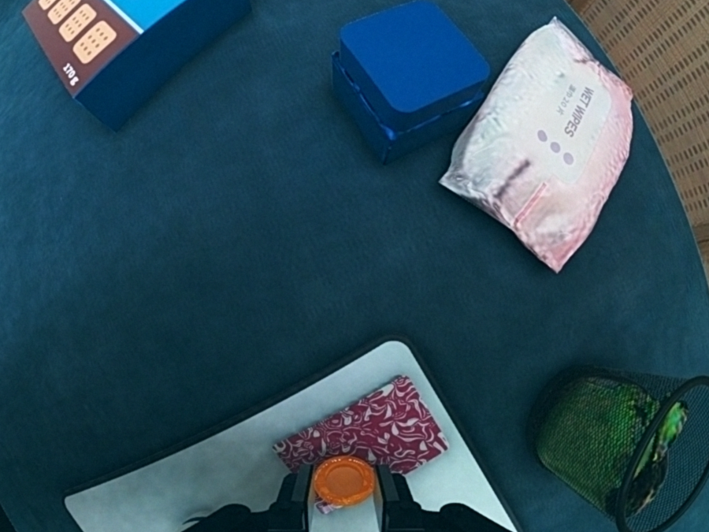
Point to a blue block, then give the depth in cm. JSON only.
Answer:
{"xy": [395, 61], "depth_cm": 14.7}

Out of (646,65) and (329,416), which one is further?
(646,65)

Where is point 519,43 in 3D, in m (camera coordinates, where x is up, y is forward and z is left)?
(0.169, 0.217, -0.130)

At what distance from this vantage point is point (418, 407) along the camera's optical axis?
0.188 metres

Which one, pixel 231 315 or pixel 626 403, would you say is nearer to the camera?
pixel 626 403

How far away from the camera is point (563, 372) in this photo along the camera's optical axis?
19.6 centimetres

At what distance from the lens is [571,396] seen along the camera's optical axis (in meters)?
0.170

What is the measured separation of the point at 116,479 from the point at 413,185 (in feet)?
0.917

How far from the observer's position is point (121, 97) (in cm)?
18.0

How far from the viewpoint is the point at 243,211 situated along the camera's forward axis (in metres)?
0.200

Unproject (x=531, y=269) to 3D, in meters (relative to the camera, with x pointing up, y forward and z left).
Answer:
(-0.003, 0.204, -0.110)

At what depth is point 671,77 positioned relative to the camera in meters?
0.350

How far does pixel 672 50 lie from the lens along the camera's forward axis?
320 millimetres

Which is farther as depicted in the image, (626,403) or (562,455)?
(562,455)

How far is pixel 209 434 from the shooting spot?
0.183 meters

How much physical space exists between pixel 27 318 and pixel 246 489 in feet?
0.669

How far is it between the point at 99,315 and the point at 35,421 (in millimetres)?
123

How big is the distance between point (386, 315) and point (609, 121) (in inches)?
7.57

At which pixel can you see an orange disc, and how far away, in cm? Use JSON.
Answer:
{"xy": [357, 485], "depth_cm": 15.0}

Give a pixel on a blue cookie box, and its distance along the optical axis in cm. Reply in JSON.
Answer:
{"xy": [90, 27], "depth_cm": 14.9}

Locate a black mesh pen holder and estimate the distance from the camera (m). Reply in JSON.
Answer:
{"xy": [558, 385], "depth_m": 0.197}
